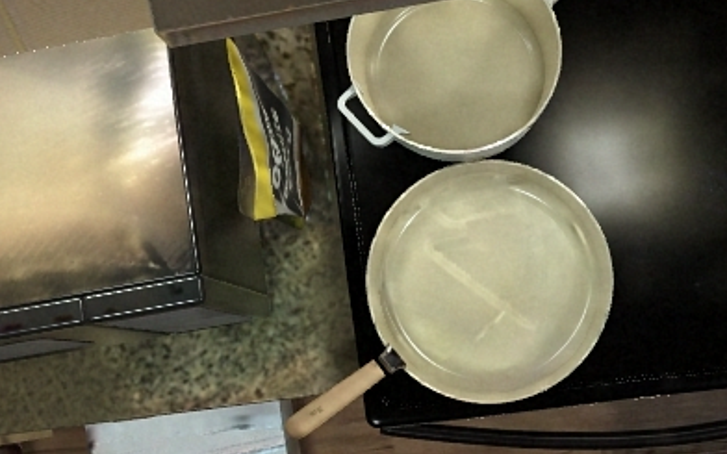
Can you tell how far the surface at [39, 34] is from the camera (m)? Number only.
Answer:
1.00
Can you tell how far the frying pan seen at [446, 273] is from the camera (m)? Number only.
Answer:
1.48
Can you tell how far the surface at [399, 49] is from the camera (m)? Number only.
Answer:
1.52
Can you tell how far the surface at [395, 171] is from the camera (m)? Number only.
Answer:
1.51
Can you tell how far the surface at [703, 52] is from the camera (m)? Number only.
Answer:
1.49
